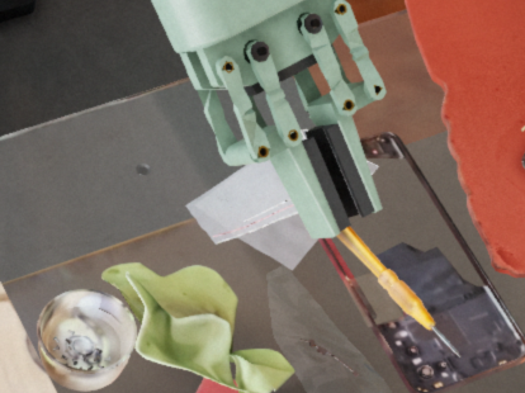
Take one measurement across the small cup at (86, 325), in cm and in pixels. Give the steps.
Physical size ≈ 5.3 cm
Opposite edges: (86, 289), (86, 391)
Size in the image = 391 − 289 = 102 px
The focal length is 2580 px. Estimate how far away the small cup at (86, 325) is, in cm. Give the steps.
Distance from the camera = focal length × physical size ÷ size in the image = 2580 × 5.3 ÷ 102 = 134.1 cm
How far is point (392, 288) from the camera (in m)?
1.309
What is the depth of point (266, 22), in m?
1.288
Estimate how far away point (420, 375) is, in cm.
136.8
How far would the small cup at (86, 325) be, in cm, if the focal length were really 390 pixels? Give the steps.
Distance from the camera = focal length × physical size ÷ size in the image = 390 × 5.3 ÷ 102 = 20.3 cm
